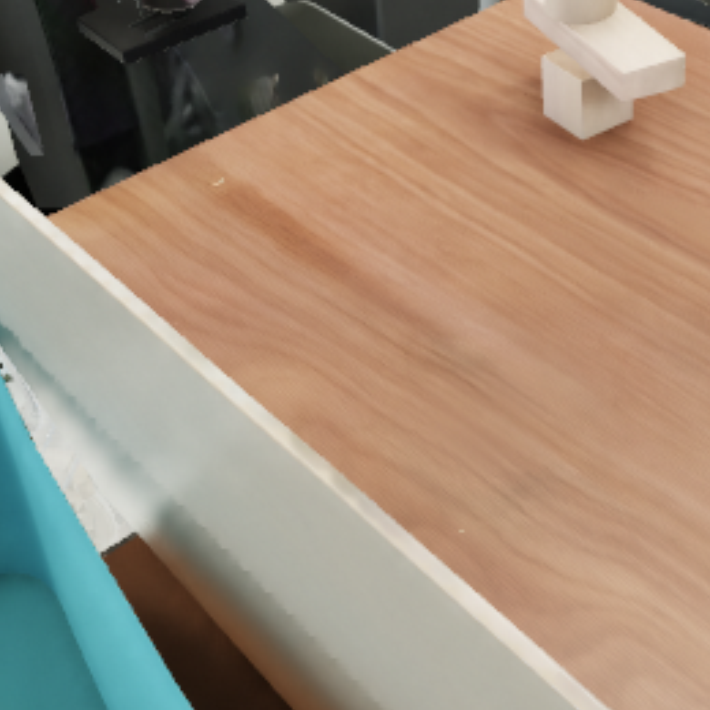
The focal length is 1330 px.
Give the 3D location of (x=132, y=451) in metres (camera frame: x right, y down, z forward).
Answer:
(-0.067, 0.029, 0.407)

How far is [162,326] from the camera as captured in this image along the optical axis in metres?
0.245

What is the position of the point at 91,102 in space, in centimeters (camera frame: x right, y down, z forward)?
(-29.5, -28.5, 151.6)

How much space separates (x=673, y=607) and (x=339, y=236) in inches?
8.61

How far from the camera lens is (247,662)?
1.818ft

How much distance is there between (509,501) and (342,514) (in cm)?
20.9

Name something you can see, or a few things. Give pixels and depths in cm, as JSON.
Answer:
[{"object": "long wooden plank block", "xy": [626, 58], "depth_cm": 52.7}]

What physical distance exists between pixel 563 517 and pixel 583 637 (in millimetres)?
45

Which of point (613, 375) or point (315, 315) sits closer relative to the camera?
point (613, 375)

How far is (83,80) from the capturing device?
1.496 m

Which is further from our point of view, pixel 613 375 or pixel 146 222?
pixel 146 222

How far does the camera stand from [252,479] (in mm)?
266

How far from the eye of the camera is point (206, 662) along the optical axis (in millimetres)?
557

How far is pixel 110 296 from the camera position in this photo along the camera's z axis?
0.840 ft

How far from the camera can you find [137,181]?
0.579 m

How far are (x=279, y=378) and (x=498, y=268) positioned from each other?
97mm

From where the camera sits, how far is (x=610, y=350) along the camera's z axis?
463mm
